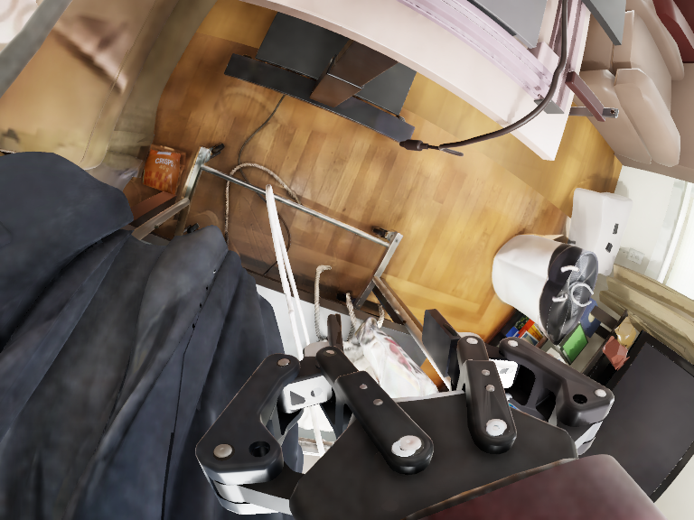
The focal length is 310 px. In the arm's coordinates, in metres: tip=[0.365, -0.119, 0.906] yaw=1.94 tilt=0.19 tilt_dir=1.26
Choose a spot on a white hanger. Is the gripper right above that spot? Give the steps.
White hanger: at (278, 250)
Where the gripper would land: (291, 176)
Offset right in the image ~ -0.054 m
Offset up in the image ~ -0.001 m
Image right, in the arm's axes = (cos(yaw), sin(yaw)) = (cos(1.94), sin(1.94)) = (-0.361, 0.933)
Image up, in the arm's axes = (-sin(yaw), cos(yaw)) = (-0.933, -0.361)
Move = offset right * image right + offset up * image up = -0.054 * (-0.361, 0.933) + (-0.001) * (-0.933, -0.361) = (0.020, -0.050) m
New position = tip + move = (0.365, -0.119) + (0.020, -0.050) = (0.385, -0.169) m
Length of the move = sqrt(0.020**2 + (-0.050)**2) = 0.054 m
Lined up (within 0.02 m)? 0.054 >= 0.02, so no
